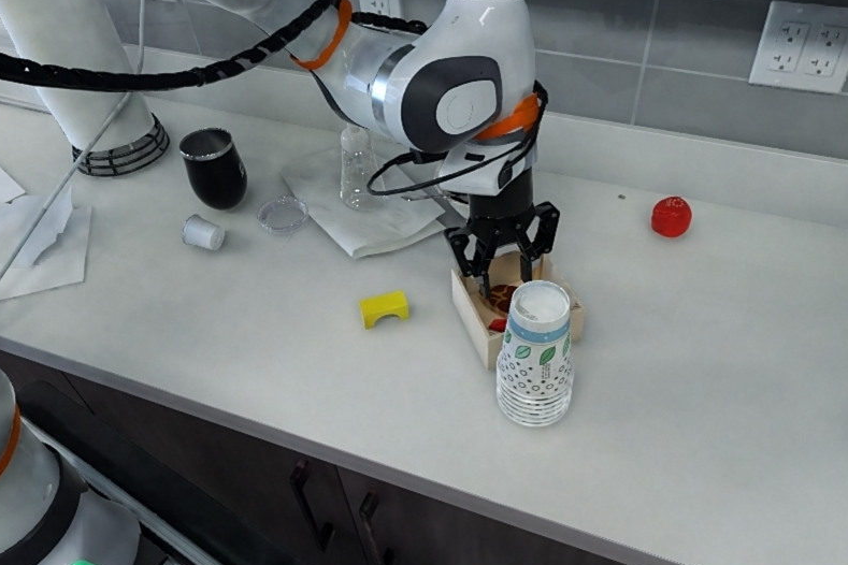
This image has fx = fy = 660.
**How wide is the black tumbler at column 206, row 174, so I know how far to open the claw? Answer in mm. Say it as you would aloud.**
eighty-six millimetres

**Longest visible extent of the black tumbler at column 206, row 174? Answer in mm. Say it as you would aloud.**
one hundred thirty-one millimetres

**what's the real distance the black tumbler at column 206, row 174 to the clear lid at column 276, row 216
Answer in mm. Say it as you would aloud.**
one hundred twenty-one millimetres

